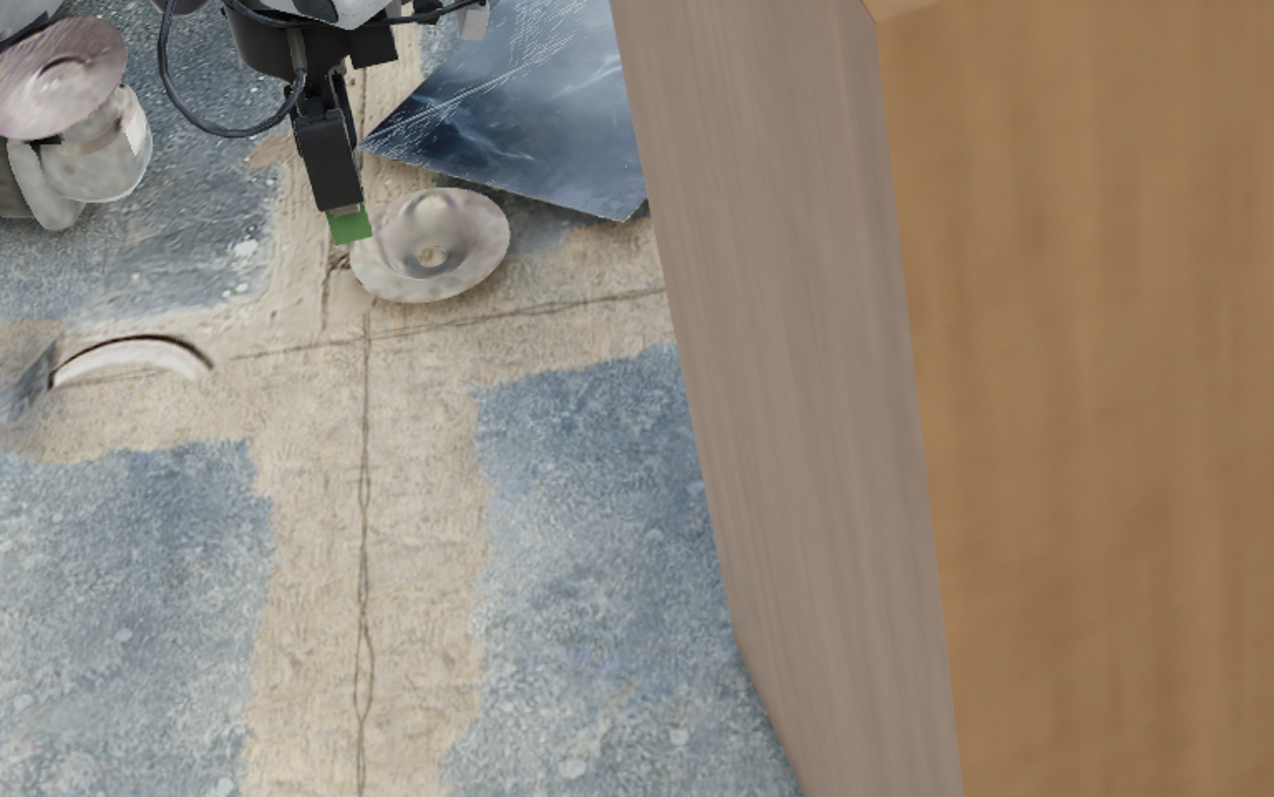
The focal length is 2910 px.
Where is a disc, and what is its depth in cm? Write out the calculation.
Position in the image: (460, 223)
Edges: (350, 261), (509, 229)
Size in the image = √((509 - 350)² + (261 - 229)²) = 162 px
Real size ≈ 9.9 cm
Depth = focal length × real size / size in the image = 2910 × 9.9 / 162 = 177.8 cm
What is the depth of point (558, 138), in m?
1.84
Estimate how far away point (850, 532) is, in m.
1.08
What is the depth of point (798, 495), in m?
1.17
